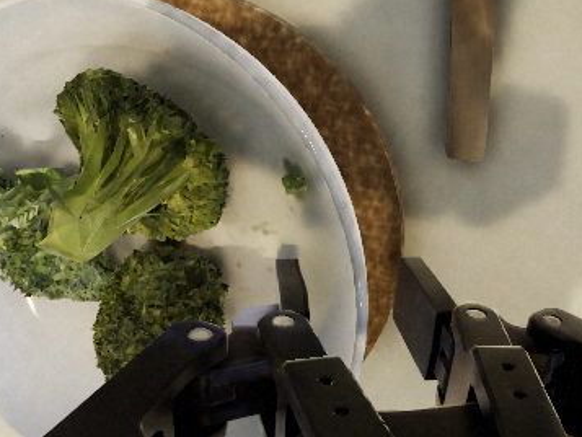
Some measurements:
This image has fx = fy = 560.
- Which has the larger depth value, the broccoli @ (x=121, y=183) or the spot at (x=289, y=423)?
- The broccoli @ (x=121, y=183)
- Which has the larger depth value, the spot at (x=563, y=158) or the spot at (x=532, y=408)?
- The spot at (x=563, y=158)
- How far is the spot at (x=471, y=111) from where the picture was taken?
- ~6.9 in
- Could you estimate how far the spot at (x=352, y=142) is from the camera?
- ~7.3 in
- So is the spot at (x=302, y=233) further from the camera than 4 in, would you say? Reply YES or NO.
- YES
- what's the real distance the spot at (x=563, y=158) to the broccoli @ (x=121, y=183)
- ~5.7 in
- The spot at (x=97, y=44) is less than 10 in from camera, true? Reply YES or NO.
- YES
